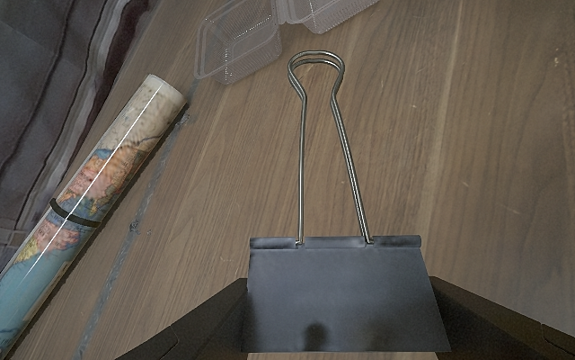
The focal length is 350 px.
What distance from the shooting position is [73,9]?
654mm

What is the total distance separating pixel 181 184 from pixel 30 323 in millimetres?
295

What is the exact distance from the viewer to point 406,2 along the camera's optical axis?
37.3cm

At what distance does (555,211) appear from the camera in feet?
0.73

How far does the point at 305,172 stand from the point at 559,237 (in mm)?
202

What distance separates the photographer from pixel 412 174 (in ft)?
0.93

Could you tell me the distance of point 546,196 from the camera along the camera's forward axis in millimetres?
228

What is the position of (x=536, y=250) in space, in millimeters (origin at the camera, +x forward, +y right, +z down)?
(218, 158, 45)

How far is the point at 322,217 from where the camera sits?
31.0cm

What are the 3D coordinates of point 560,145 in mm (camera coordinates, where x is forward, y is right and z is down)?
(237, 187, -24)

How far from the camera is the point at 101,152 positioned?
461 millimetres

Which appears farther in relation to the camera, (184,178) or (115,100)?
(115,100)

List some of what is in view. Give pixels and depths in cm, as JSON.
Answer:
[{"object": "binder clip", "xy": [287, 295], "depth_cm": 9.3}, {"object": "rolled map", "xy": [65, 238], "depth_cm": 45.0}]

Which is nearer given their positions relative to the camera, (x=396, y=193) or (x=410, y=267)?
(x=410, y=267)

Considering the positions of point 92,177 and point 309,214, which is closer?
point 309,214

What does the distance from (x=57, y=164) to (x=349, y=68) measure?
21.40 inches

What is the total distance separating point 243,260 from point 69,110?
0.50 m

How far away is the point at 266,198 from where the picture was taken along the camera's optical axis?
354 mm
